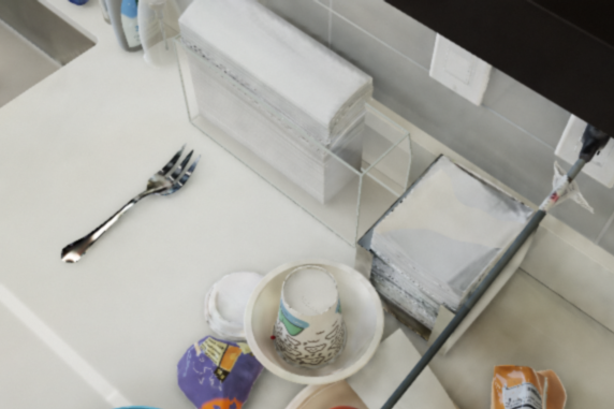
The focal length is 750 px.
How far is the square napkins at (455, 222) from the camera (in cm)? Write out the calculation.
Actual span ≈ 12.1 cm
Edges: (412, 189), (497, 256)
Span in pixels = √((497 − 412)² + (256 − 189)²) = 108 px
Depth = focal length × actual span / span in pixels = 750 × 12.1 / 108 = 84.0 cm
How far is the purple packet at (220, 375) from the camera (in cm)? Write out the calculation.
Actual span ≈ 8.8 cm
Edges: (195, 342), (242, 404)
Span in pixels = √((242 − 195)² + (404 − 342)²) = 78 px
Depth = focal length × actual span / span in pixels = 750 × 8.8 / 78 = 84.6 cm
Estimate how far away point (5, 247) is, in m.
0.93
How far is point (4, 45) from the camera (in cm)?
132.8
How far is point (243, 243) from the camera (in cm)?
95.1
